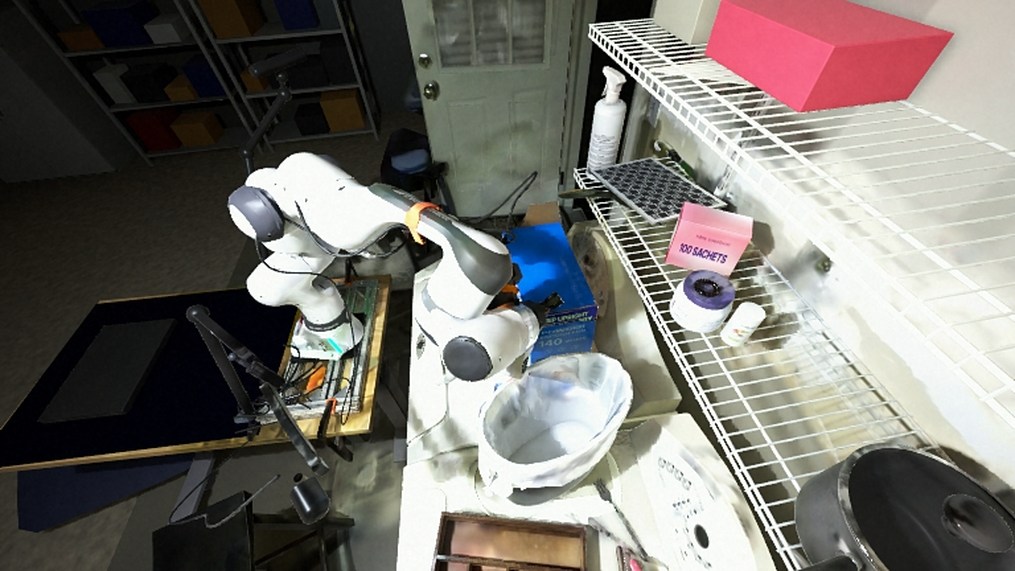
Of the box at pixel (790, 69) and the trash can at pixel (539, 456), the shallower in depth is the box.
The image puts the dark grey rectangular slab at pixel (106, 377) at a depth of 46.8 inches.
Judging from the image, the trash can at pixel (539, 456) is about 13.6 inches long.
